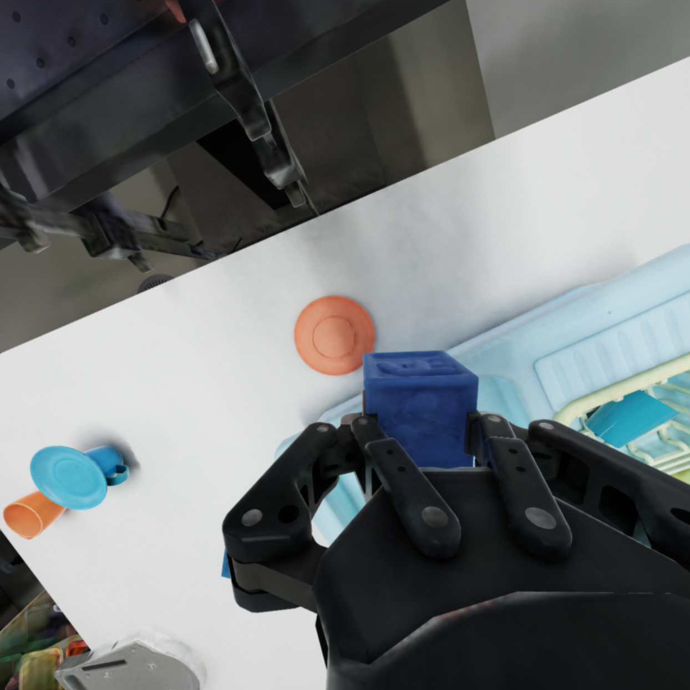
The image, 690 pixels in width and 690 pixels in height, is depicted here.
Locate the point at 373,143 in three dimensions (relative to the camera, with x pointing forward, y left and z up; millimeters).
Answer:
(676, -68, 508)

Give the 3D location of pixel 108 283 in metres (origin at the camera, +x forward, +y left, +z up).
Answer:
(0.997, 0.910, 0.233)

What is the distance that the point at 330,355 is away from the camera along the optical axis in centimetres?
31.4

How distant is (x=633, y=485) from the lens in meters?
0.081

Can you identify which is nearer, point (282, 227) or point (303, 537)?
point (303, 537)

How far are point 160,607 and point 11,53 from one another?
69.5cm

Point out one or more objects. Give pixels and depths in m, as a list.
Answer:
- orange plate [335, 344]: 0.311 m
- orange cup [38, 516]: 0.353 m
- yellow green dish rack [600, 399]: 0.205 m
- blue round dish [59, 471]: 0.330 m

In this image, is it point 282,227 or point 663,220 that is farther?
point 282,227

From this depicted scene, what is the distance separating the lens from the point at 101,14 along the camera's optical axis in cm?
15.6

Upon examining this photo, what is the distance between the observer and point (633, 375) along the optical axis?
8.09 inches

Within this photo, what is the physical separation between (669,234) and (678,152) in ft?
0.243

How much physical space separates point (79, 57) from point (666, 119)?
47.2 cm

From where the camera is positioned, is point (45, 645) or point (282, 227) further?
point (45, 645)

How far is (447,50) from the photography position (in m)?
0.786

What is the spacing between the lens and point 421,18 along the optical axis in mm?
774

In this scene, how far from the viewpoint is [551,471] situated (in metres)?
0.107

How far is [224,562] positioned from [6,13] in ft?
1.700

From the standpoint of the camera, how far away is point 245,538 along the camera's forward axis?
6.6cm
